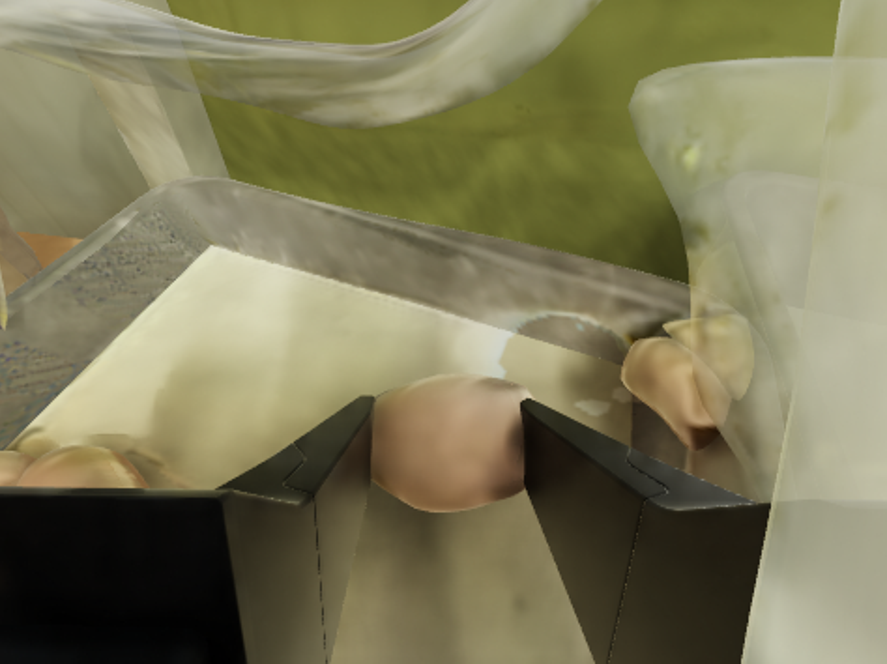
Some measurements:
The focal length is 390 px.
Query: Would you need to slide right to line up with the clear bag near (x=255, y=68)? Write 1 for yes and 0 for no.
Result: 0
Query: Along the tool's up/down axis, how far is the clear bag near (x=255, y=68) from the gripper's pointing line? Give it in inches. Tell me briefly.
Result: You need 3.8 inches up.
Query: What forward distance along the gripper's pointing direction separates the fingertips from the clear bag near (x=255, y=68)? Give it in inches. Tell me briefly.
Result: Around 1.7 inches forward.
